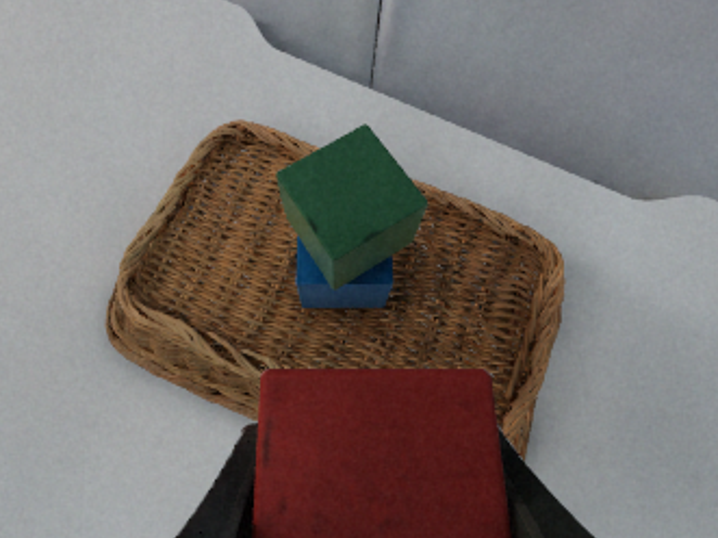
Which is the more faraway one, the blue cube near x=306, y=280 or the green cube near x=352, y=224? Use a full sentence.
Answer:
Between the blue cube near x=306, y=280 and the green cube near x=352, y=224, the one lying at greater depth is the blue cube.
If you measured straight from pixel x=627, y=523 to the green cube near x=352, y=224 with a ruler, what would you get? Use a full sentence.
Answer:
The 3D distance between pixel x=627, y=523 and the green cube near x=352, y=224 comes to 277 mm.
I want the depth gap: how far behind pixel x=345, y=426 is pixel x=716, y=363? Use a full sentence.
Answer:
The front-to-back separation from pixel x=345, y=426 back to pixel x=716, y=363 is 270 mm.
Camera distance of pixel x=627, y=523? Tell me briefly.
Answer:
The depth at pixel x=627, y=523 is 346 mm.
Estimate depth: pixel x=209, y=389. Tell me briefly.
Answer:
Along the camera's viewing axis, pixel x=209, y=389 is 336 mm out.
